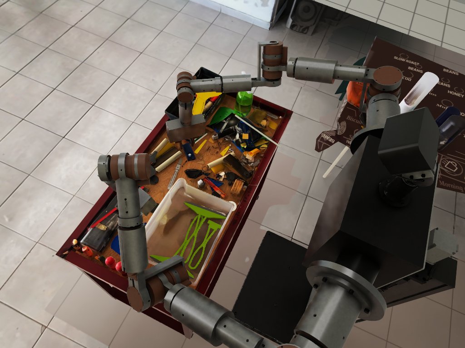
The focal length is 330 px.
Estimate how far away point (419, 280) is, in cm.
84.9
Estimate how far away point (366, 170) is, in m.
0.76
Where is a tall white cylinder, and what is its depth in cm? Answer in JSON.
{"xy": [422, 91], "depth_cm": 143.8}
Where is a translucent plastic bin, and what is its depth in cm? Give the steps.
Location: (176, 224)
Edges: (152, 214), (214, 245)
Size in pixels = sqrt((214 - 152)**2 + (245 - 214)**2) = 69 px
Actual size ~ 24.8 cm
Depth = focal length * actual size / size in pixels = 330 * 24.8 / 69 = 118.6 cm
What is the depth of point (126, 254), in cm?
70.5
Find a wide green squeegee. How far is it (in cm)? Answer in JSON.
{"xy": [204, 212], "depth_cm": 123.3}
